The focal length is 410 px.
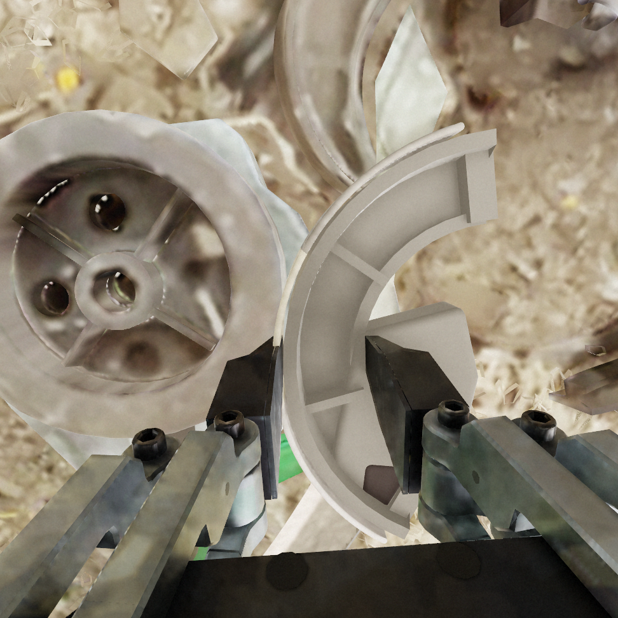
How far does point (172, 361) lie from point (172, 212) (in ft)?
0.204

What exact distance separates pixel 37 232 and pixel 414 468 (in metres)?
0.159

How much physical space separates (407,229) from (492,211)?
0.024m

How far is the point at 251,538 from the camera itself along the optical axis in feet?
0.239

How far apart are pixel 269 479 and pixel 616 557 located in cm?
6.0

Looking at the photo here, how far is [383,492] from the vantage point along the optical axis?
0.447 ft

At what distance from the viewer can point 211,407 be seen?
82 mm

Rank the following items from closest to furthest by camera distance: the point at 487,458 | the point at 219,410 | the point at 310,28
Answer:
the point at 487,458, the point at 219,410, the point at 310,28

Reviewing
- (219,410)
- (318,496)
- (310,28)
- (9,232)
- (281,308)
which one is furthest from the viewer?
(318,496)

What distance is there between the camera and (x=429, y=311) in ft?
0.431

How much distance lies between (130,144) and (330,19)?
0.352 feet

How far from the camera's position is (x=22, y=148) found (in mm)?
143

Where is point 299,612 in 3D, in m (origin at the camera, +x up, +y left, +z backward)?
(-0.031, 0.001, -0.041)

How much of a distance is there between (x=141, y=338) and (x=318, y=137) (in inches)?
4.70

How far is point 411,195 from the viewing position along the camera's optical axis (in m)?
0.124

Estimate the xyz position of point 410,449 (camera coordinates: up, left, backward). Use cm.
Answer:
(-2.8, -2.0, -8.2)

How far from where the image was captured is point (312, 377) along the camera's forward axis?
0.134 m

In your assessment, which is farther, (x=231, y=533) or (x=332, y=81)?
(x=332, y=81)

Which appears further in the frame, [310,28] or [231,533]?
[310,28]

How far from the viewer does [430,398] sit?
8.2 cm

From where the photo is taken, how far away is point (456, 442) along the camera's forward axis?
66 millimetres

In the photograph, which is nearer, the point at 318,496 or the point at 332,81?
the point at 332,81

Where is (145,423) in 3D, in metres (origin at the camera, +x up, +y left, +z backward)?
(-0.045, 0.065, -0.161)
